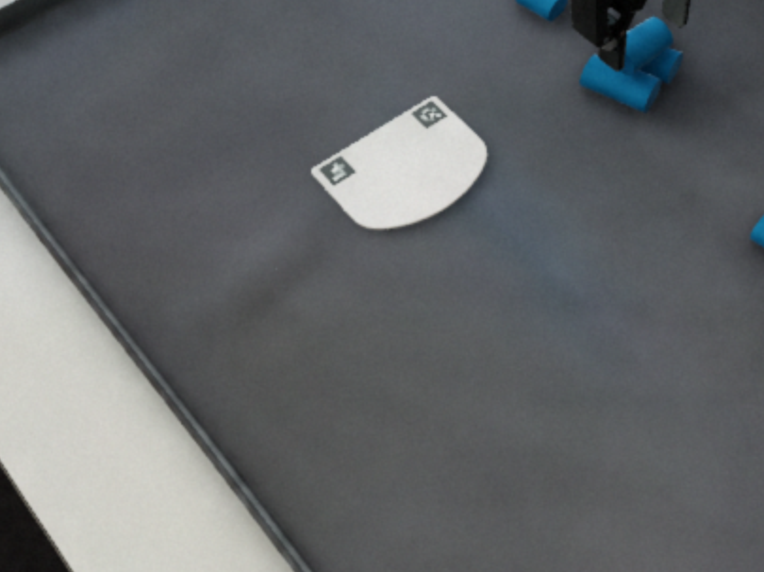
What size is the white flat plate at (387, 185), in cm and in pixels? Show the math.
Actual size ≈ 11.9 cm
Edges: (345, 209), (473, 131)
Size in the image = √((473 - 345)² + (209 - 131)²) = 150 px
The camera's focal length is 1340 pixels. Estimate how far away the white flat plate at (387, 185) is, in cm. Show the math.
Distance = focal length · actual size / size in the image = 1340 · 11.9 / 150 = 106.3 cm
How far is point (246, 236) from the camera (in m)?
0.98
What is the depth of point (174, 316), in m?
0.94
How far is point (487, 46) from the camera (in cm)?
110.7
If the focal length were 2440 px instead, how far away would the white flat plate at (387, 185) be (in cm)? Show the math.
Distance = focal length · actual size / size in the image = 2440 · 11.9 / 150 = 193.6 cm
